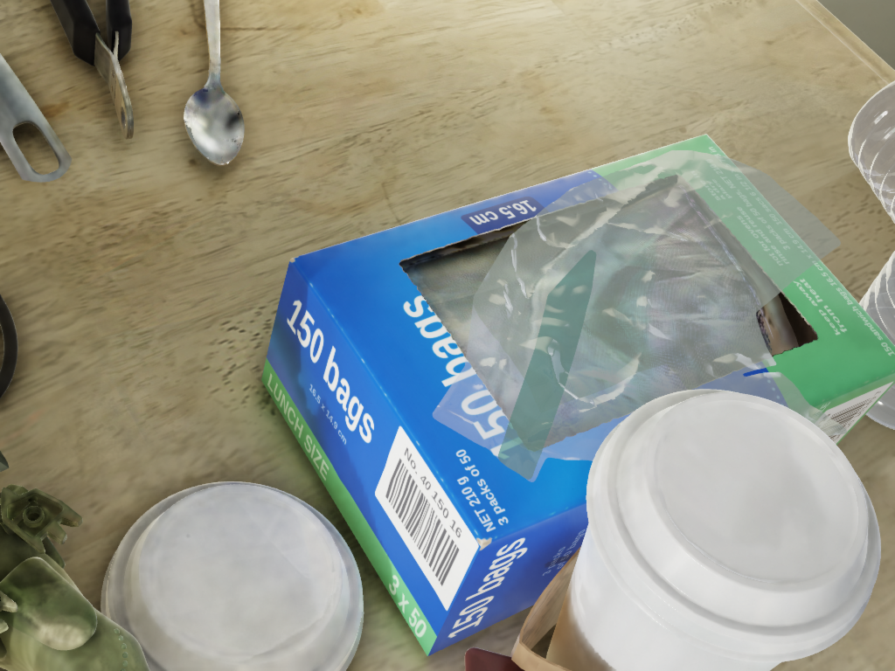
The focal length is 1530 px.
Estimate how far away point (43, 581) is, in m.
0.472
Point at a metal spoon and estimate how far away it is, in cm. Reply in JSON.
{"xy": [211, 121], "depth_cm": 67.6}
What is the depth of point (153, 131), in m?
0.667
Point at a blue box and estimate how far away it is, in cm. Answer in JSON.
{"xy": [501, 520], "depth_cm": 48.8}
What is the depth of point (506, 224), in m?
0.564
